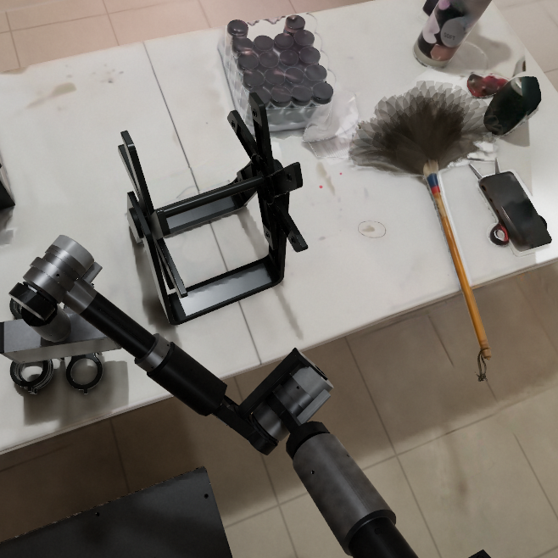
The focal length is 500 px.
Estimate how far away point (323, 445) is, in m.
0.593
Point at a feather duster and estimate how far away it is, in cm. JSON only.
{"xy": [404, 123], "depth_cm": 102.4}
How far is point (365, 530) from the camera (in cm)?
50.9
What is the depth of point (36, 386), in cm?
81.2
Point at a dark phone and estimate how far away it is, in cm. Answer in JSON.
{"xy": [500, 192], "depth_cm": 105.2}
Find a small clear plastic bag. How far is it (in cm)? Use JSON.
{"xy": [313, 131], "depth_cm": 106.6}
